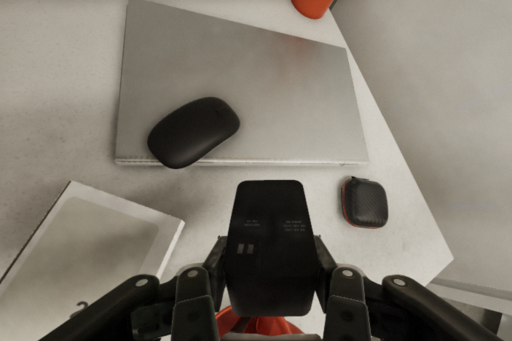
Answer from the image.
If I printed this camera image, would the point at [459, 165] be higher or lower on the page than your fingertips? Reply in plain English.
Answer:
In the camera image, the point at [459, 165] appears higher than the fingertips.
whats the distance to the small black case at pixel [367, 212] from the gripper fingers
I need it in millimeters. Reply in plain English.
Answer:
The distance from the fingertips to the small black case at pixel [367, 212] is 225 millimeters.
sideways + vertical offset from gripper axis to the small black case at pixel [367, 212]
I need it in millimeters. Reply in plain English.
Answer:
To line the gripper up with the small black case at pixel [367, 212] in its own frame, it should move 143 millimeters to the right and 28 millimeters down.
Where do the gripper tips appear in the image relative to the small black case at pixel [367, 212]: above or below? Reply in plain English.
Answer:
The gripper tips appear below the small black case at pixel [367, 212] in the image.
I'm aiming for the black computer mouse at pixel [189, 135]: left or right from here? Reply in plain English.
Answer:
The black computer mouse at pixel [189, 135] is positioned to the gripper's left.
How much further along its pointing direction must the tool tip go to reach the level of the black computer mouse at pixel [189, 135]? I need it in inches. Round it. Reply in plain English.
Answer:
Counting only the direction the gripper points, the black computer mouse at pixel [189, 135] is ahead of the jaw tips by 4 inches.
